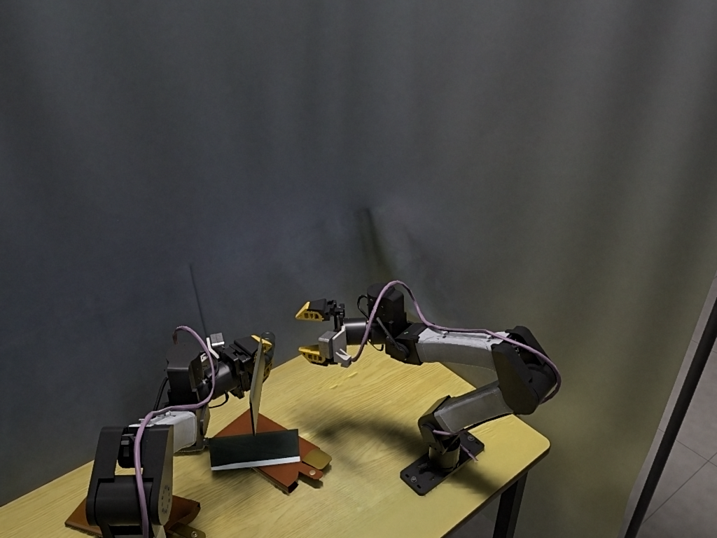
Input: What distance separates the spot at pixel <422, 352> from the camera? No need to be exact.
Output: 1.2 metres
Input: How far does the camera sit from the black cleaver at <258, 382>? No need to be exact.
Output: 1.1 metres
Input: Would the reddish-brown blade guard at <283, 474> be more than 2 metres from the camera in this shot?
Output: No
Input: What distance is the spot at pixel <318, 461> from the camera at? No need to be exact.
Output: 1.3 metres
Input: Need depth of the spot at pixel <196, 511> from the camera. No need to be exact.
Output: 1.2 metres
Input: From this vantage point, how far off is the spot at pixel <276, 492>? No need to be exact.
Output: 1.3 metres
Input: What's the camera depth reading for the spot at pixel <215, 511>? No need to be exact.
Output: 1.2 metres
